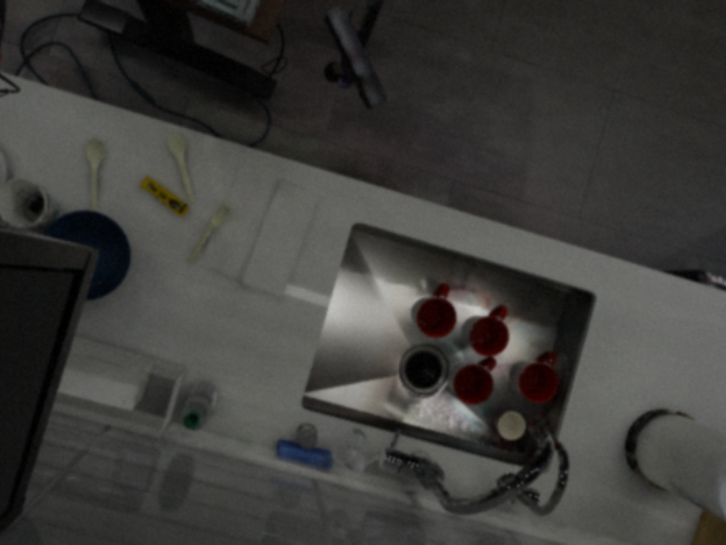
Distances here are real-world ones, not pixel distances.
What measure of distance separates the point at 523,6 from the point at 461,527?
5.959 feet

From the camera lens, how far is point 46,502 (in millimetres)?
922

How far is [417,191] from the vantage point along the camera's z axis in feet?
7.977

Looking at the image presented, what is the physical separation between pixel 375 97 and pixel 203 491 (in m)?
0.710

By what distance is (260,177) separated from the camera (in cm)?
150.6

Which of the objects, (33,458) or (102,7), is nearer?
(33,458)

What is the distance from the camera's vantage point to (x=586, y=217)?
2512 millimetres

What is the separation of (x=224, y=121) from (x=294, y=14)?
42.8 centimetres

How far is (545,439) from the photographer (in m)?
1.258

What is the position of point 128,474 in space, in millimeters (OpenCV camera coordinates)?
(-367, 317, 1120)

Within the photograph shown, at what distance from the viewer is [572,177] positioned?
8.220 feet

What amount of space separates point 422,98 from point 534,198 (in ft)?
1.673

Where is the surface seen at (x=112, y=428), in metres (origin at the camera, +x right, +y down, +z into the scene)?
(-0.474, 0.295, 1.354)

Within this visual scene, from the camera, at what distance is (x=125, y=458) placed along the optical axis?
119.8cm

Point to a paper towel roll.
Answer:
(665, 461)

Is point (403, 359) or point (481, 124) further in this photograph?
point (481, 124)

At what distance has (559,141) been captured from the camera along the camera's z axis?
2.499 metres

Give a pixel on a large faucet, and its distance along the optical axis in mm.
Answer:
[492, 497], 1187 mm

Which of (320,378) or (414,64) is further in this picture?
(414,64)

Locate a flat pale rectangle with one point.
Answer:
(273, 236)
